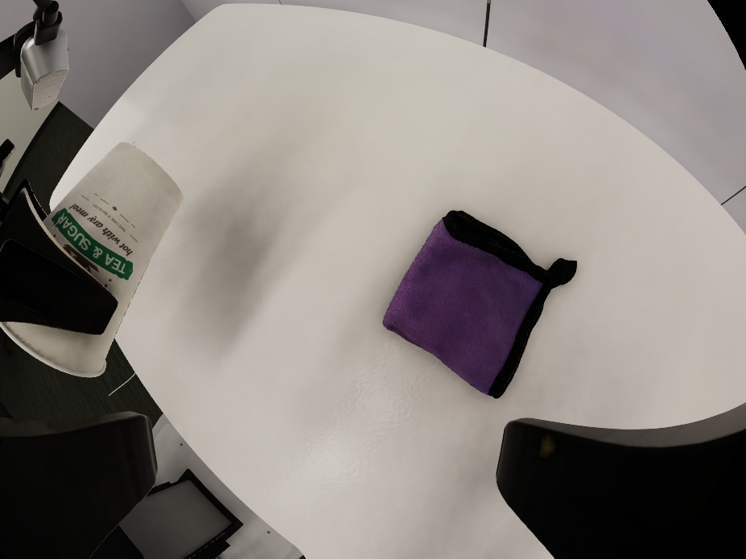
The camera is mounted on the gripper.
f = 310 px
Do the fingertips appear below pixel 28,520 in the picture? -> no
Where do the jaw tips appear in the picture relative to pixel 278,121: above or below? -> below
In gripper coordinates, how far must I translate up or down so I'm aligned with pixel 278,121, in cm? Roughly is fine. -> 24 up
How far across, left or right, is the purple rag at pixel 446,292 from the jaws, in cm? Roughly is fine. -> 8 to the right
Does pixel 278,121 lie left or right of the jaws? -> left
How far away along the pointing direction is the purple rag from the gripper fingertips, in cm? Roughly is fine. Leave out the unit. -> 15
